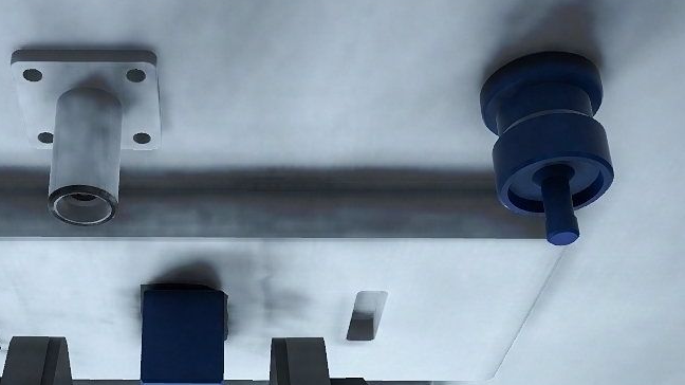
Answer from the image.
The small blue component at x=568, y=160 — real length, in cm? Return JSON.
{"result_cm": 2.3}

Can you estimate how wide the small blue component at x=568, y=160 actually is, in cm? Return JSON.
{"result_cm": 1.3}

